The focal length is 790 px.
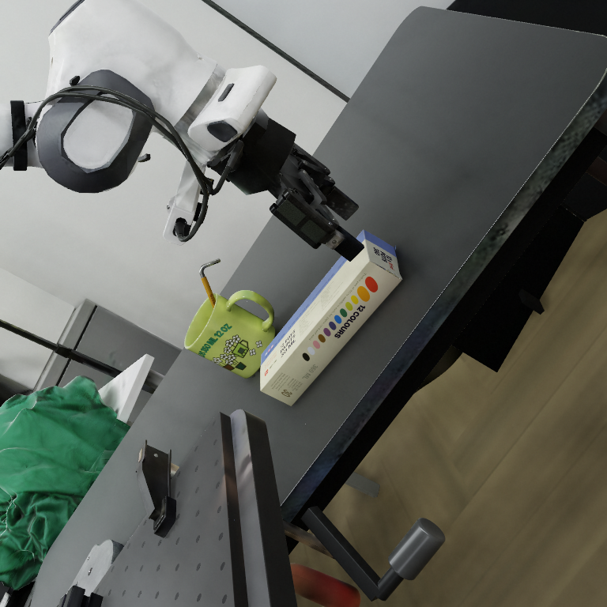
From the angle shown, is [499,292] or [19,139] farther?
[499,292]

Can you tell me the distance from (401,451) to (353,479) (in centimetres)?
15.1

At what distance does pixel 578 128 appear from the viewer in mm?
705

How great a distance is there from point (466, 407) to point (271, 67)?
950 millimetres

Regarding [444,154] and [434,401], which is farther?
[434,401]

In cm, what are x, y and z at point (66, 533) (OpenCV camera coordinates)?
(-46.6, 45.2, 156.4)

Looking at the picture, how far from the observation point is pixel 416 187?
3.027 feet

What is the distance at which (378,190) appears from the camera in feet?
3.361

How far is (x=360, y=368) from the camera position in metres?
0.817

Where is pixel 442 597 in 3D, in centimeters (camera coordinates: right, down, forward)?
(29.9, 63.4, 171.2)

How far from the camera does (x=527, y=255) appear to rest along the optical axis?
1911 millimetres

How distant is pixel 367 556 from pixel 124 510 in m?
0.916

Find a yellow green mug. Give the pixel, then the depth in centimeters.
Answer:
(234, 343), 105.4 centimeters

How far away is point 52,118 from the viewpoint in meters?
0.691

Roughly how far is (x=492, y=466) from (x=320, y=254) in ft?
2.974

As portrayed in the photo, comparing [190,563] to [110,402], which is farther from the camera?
[110,402]

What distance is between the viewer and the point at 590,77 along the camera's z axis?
27.93 inches

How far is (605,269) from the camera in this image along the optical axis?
5.865ft
